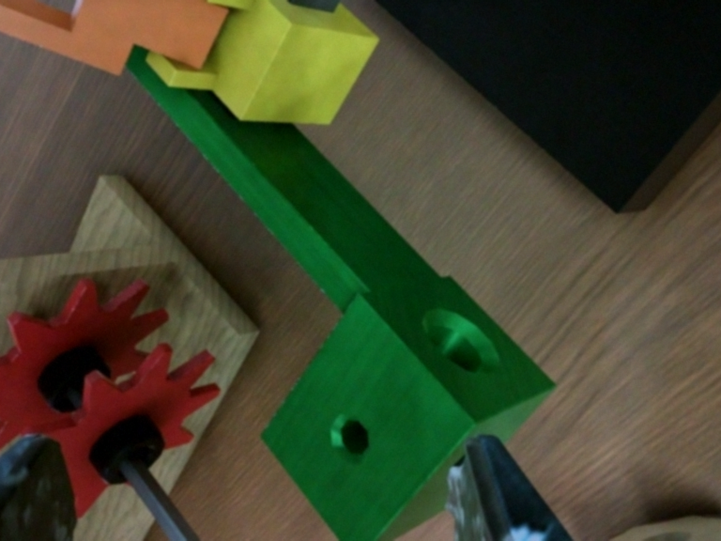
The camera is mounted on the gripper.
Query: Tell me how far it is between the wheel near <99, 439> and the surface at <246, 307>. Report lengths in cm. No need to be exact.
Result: 9 centimetres.
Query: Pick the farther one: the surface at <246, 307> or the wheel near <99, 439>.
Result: The surface at <246, 307>.
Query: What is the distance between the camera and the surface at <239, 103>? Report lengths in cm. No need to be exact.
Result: 15 centimetres.
